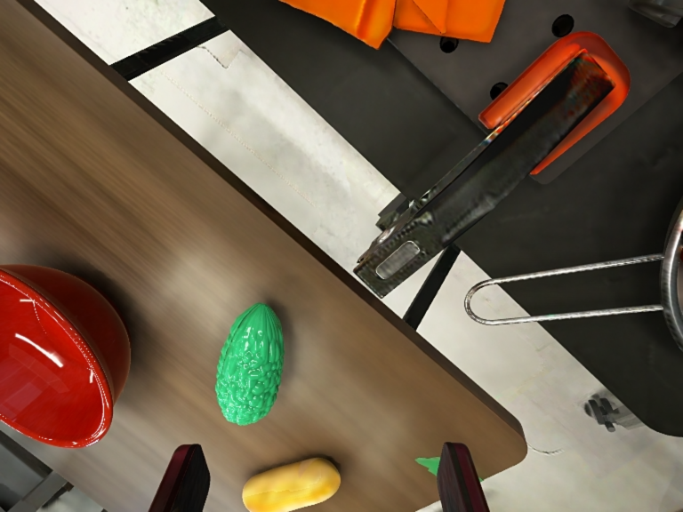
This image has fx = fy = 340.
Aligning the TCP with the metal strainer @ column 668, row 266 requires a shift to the right.
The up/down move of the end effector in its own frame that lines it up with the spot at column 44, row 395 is 13.6 cm down.
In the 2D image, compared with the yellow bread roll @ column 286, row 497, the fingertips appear higher.
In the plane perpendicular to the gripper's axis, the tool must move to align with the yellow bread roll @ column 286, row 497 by 3.7 cm left and 19.0 cm down.
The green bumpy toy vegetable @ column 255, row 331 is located 10.3 cm from the end effector's fingertips.
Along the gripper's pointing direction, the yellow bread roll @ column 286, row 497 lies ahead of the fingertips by 7.6 cm.
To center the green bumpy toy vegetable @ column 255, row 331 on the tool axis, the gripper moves 4.6 cm left and 3.1 cm down.
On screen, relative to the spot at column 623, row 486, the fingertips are higher.
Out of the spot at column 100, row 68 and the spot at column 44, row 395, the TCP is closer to the spot at column 100, row 68.
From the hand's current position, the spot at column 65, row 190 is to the left.
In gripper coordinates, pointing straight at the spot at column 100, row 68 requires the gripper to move up.
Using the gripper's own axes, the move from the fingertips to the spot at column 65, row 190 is 18.8 cm left, 3.2 cm up and 16.2 cm forward.
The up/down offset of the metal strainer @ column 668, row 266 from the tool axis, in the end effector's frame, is 4.6 cm up.
